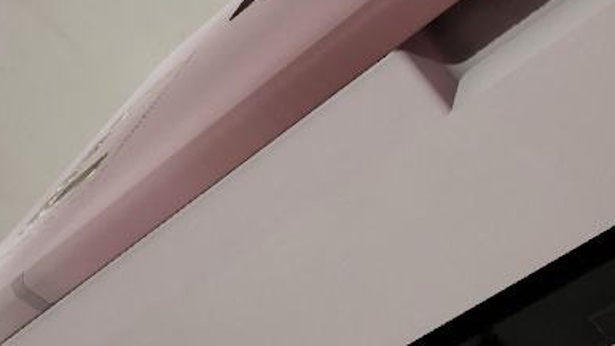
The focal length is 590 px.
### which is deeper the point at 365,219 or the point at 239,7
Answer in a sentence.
Of the point at 365,219 and the point at 239,7, the one farther from the camera is the point at 239,7.

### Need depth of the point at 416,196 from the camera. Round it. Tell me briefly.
The point at 416,196 is at a depth of 14 cm.

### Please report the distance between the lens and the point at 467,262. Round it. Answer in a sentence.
By my estimate, the point at 467,262 is 15 cm from the camera.

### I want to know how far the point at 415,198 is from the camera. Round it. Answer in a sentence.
The distance from the camera to the point at 415,198 is 14 cm.

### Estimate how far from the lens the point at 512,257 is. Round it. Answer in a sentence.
Measured from the camera, the point at 512,257 is 15 cm away.

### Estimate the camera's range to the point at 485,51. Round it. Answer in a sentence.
The point at 485,51 has a depth from the camera of 14 cm.

